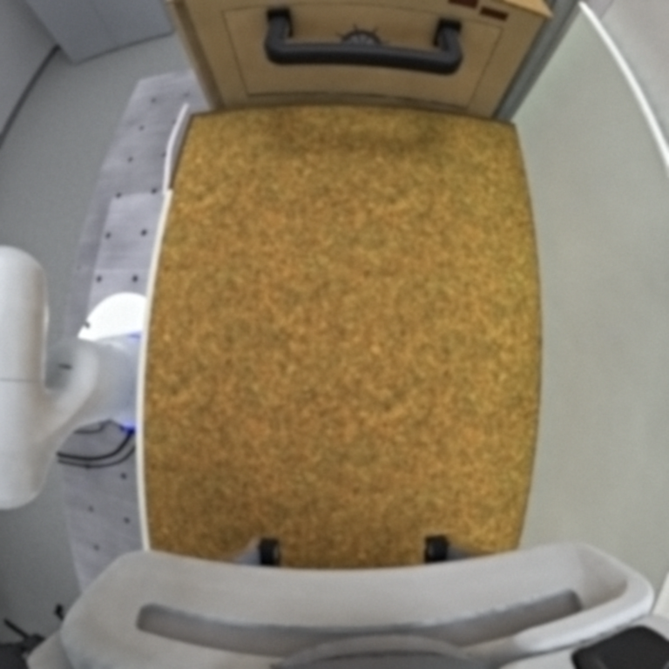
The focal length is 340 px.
Range to the spot at (222, 637)? Use millimeters. Just the number. -> 70
Camera distance of the spot at (430, 398)? Use millimeters. Just the number. -> 361
How far back from the lens is the spot at (332, 202)? Use millimeters. Just the number. -> 389
Would you say the spot at (404, 500) sits under 200 mm away from the camera? Yes or no? -> no
